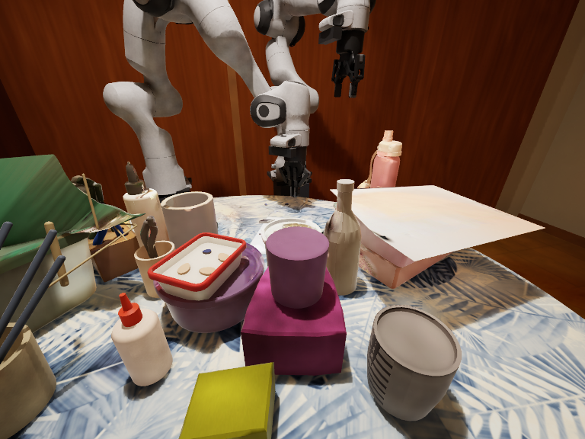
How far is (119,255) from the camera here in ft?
1.61

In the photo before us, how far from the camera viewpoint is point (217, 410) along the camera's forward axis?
0.758 feet

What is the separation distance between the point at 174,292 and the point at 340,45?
0.73 m

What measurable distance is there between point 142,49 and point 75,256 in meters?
0.66

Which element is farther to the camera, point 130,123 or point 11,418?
point 130,123

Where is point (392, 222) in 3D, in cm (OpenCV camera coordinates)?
(17.9, 0.6, 42.1)

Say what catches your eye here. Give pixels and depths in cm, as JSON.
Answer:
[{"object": "purple cylinder", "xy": [299, 276], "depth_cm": 28.9}, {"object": "magenta box", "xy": [262, 332], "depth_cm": 28.8}, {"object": "striped grey pot", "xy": [401, 350], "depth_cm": 25.0}]

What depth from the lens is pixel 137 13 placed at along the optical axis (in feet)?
2.15

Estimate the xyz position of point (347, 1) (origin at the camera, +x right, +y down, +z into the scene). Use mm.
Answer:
(141, -557, 602)

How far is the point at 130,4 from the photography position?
64.8 centimetres

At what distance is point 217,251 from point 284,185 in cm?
70.2

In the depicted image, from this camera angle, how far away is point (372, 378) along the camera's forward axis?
0.917 feet

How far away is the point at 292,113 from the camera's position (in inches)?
26.96

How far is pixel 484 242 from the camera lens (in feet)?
1.17

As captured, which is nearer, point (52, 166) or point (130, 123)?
point (52, 166)

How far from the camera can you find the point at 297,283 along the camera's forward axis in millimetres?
295

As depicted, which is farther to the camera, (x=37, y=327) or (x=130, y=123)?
(x=130, y=123)

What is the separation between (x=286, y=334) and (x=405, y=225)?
0.889 ft
